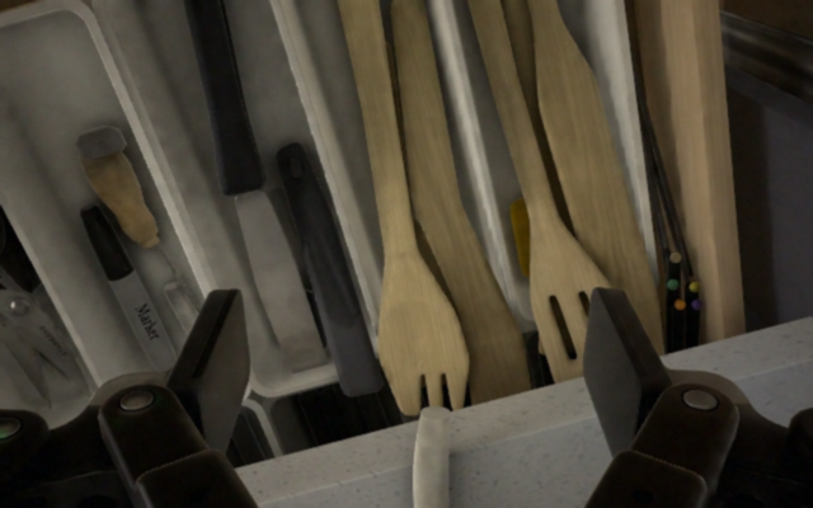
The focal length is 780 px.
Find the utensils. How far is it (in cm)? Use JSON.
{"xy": [277, 227], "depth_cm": 50.2}
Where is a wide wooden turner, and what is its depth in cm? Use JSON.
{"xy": [579, 132], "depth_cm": 49.1}
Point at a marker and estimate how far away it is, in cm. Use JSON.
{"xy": [160, 360], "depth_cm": 55.8}
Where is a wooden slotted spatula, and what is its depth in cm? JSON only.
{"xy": [565, 258], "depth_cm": 50.6}
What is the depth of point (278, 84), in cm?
49.9
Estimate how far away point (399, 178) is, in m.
0.493
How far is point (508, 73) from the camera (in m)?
0.483
